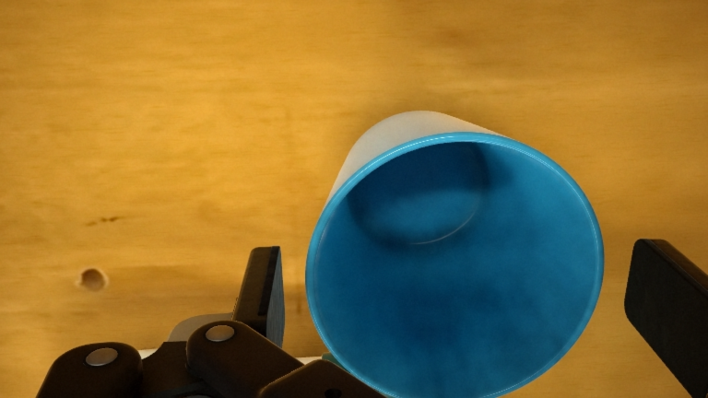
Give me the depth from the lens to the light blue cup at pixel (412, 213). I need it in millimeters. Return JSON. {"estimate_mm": 244}
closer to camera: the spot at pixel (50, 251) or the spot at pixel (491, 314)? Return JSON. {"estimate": "spot at pixel (491, 314)"}
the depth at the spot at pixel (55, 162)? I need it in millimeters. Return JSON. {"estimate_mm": 236}
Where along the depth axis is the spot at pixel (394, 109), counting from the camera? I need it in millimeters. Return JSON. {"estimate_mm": 233}
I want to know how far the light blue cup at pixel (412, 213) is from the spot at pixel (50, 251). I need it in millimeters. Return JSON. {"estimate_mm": 140}
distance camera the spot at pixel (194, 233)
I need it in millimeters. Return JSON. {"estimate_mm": 247}
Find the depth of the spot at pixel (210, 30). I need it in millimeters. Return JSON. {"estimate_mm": 223}
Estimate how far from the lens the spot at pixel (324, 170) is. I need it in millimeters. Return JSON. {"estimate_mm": 240}
